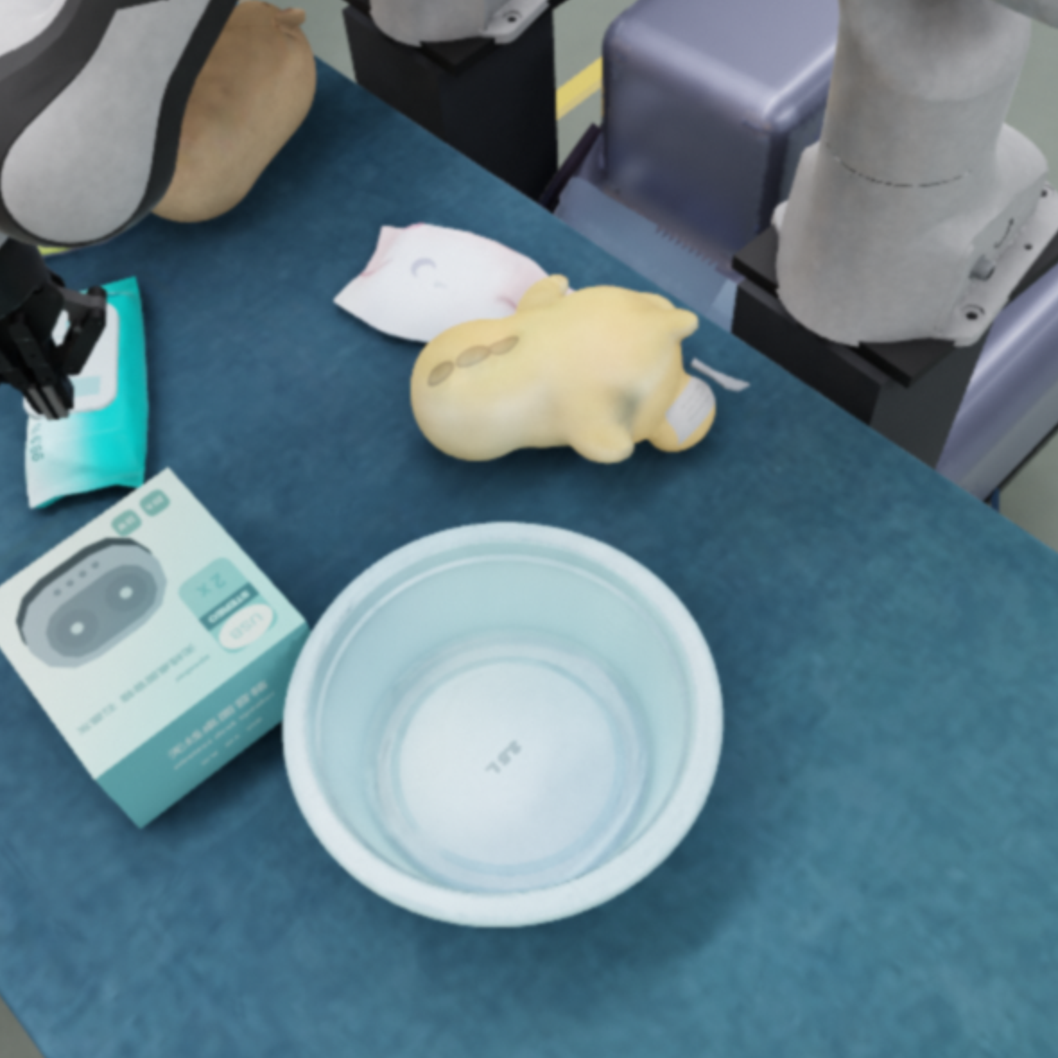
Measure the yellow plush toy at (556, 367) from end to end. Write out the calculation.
True size ≈ 18.4 cm
Edge pixels: (414, 366), (682, 369)
Size in the image = √((682 − 414)² + (369 − 366)²) = 268 px
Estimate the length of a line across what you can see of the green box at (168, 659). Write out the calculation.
True size ≈ 18.4 cm
Edge pixels: (75, 534), (239, 753)
Size in the image = √((239 − 75)² + (753 − 534)²) = 274 px
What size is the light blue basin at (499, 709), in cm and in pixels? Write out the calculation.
True size ≈ 25.7 cm
Edge pixels: (283, 724), (722, 724)
Size in the image = 722 − 283 = 439 px
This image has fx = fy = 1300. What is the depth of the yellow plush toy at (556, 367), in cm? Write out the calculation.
Distance from the camera = focal length × true size / size in the image = 1300 × 18.4 / 268 = 89.3 cm
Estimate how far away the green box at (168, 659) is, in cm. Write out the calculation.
Distance from the camera = focal length × true size / size in the image = 1300 × 18.4 / 274 = 87.3 cm
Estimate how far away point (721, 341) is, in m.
0.985
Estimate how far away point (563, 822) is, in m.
0.824
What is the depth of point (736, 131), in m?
1.085
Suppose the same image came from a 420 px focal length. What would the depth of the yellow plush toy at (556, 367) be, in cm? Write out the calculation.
Distance from the camera = focal length × true size / size in the image = 420 × 18.4 / 268 = 28.8 cm
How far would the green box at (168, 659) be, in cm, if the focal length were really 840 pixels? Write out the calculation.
Distance from the camera = focal length × true size / size in the image = 840 × 18.4 / 274 = 56.4 cm
